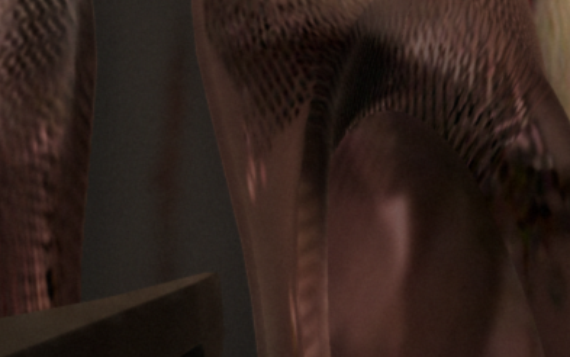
Query: Does pixel 113,173 sit beyond the 9 centimeters mark from the camera? Write 1 for yes and 0 for no.
Result: 1
Query: I need to know which of pixel 144,317 and pixel 231,81 is farther from the camera. Answer in a sentence.
Result: Depth comparison of pixel 144,317 and pixel 231,81: the farther is pixel 231,81.
Query: For this image, determine the depth of pixel 415,55. (in cm) Tell me briefly.
Result: The camera is separated from pixel 415,55 by 18.4 centimeters.
Query: Give the depth of pixel 472,51 relative to the camera. (in cm) Tell me briefly.
Result: The picture puts pixel 472,51 at a depth of 16.9 centimeters.
Query: Find the distance between pixel 231,81 and pixel 113,173. (in cm) Tell me briefly.
Result: The distance from pixel 231,81 to pixel 113,173 is 5.1 centimeters.
Query: Depth of pixel 531,5 from the viewer in cm? Answer in a sentence.
Result: From where the picture was taken, pixel 531,5 is about 23.7 centimeters away.
Query: How much is the distance from pixel 472,51 to pixel 250,84 in cm? Tell me briefly.
Result: Going straight from pixel 472,51 to pixel 250,84 covers 5.5 centimeters.
Query: What's the camera depth reading for pixel 250,84 in cm? Tell me briefly.
Result: The range from the camera to pixel 250,84 is 17.5 centimeters.
